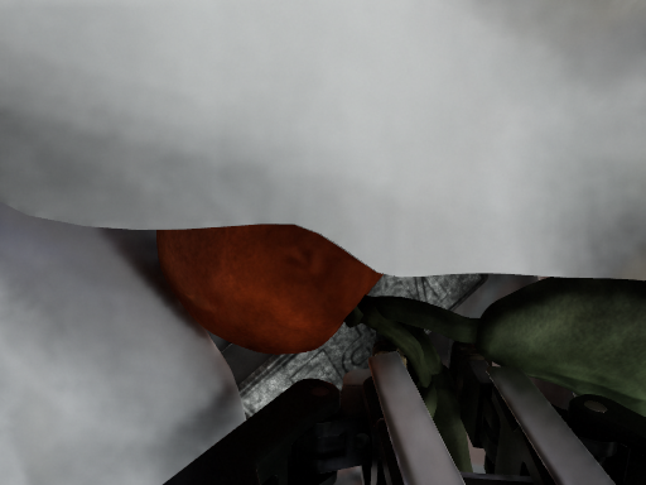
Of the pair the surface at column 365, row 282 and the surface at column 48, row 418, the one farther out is the surface at column 365, row 282.
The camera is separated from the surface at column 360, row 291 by 117 mm.
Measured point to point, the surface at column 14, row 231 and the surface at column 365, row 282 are 84 mm apart.
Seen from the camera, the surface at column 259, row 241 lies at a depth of 104 mm.
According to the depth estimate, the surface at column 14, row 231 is 91 mm from the camera.
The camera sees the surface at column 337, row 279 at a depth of 110 mm.
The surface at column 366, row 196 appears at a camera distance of 51 mm.
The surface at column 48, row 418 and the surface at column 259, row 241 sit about 56 mm from each other.
